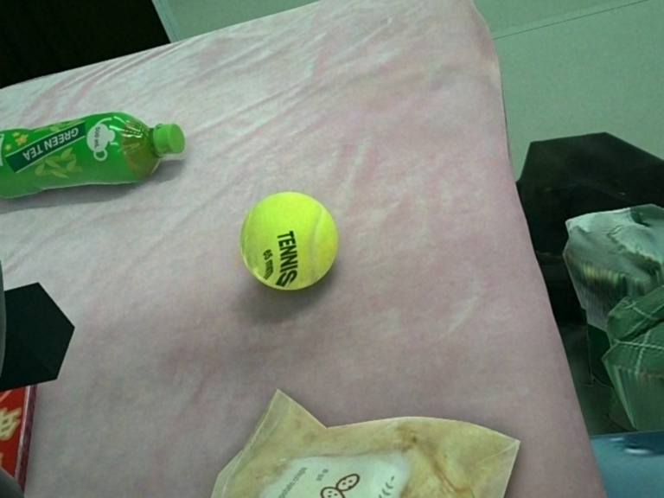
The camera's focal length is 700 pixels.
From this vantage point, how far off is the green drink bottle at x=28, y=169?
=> 67.4 centimeters
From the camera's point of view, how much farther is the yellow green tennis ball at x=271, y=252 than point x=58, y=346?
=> 19.7 centimeters
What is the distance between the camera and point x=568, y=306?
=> 116.8 centimeters
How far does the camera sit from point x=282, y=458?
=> 35.4 centimeters
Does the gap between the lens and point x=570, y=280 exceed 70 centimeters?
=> yes
